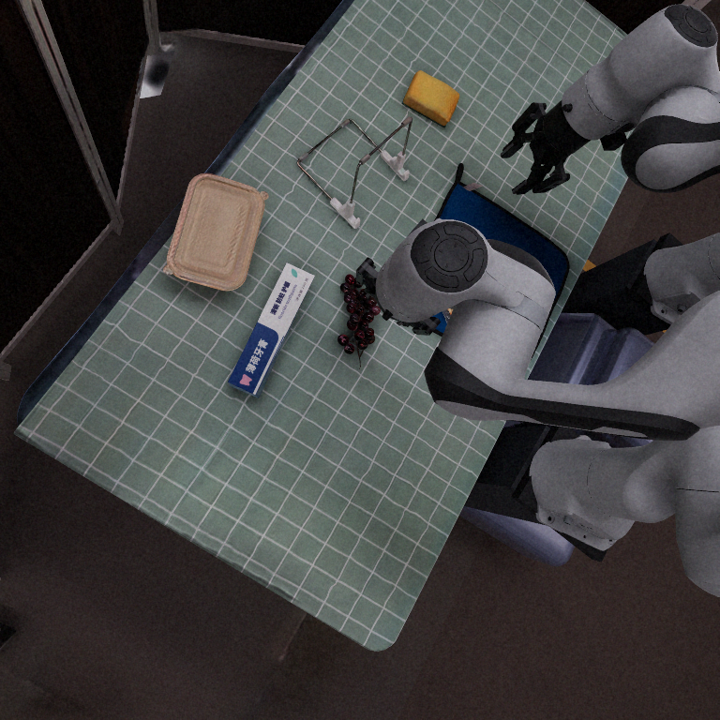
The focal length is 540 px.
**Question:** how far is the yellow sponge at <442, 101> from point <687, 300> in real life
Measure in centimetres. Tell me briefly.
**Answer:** My estimate is 62.2 cm.

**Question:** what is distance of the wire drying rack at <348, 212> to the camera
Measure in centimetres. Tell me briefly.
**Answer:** I'd estimate 96.5 cm.

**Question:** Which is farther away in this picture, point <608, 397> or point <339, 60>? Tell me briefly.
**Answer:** It's point <339, 60>.

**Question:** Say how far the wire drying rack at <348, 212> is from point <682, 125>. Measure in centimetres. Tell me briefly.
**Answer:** approx 51.7 cm

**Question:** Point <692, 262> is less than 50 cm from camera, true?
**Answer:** Nope.

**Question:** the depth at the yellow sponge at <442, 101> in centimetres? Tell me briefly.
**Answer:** The yellow sponge at <442, 101> sits about 104.4 cm away.

